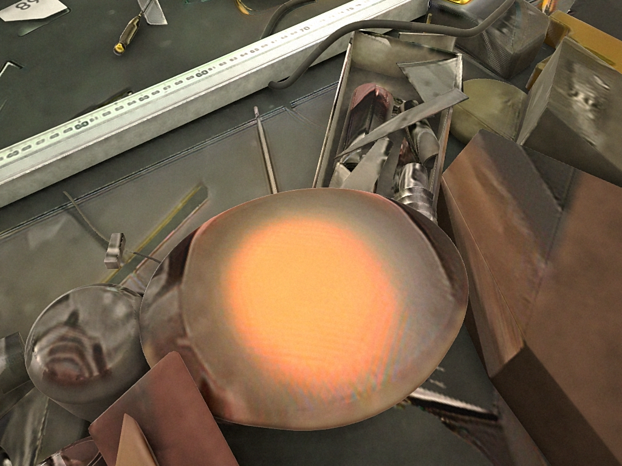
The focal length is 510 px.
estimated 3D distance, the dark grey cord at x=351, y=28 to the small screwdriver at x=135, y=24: 20.5 centimeters
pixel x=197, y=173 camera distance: 37.7 centimeters
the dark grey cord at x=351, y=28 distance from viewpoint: 37.4 centimeters
